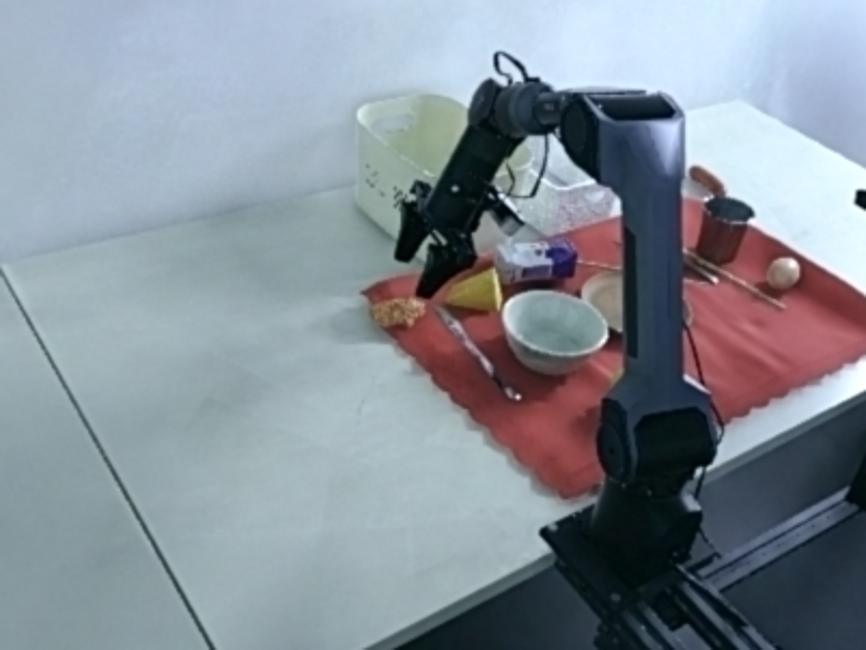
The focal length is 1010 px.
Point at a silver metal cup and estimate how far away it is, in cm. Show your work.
Location: (716, 231)
Edges: (720, 264), (731, 198)
Span in pixels = √((731 − 720)² + (264 − 198)²) = 67 px
Actual span ≈ 10.2 cm
Distance = focal length × actual span ÷ span in pixels = 1010 × 10.2 ÷ 67 = 153.8 cm
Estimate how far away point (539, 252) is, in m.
1.344
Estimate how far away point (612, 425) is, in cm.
88.0
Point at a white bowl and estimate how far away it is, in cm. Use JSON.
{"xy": [554, 323], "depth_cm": 127.4}
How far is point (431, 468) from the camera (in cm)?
106.2
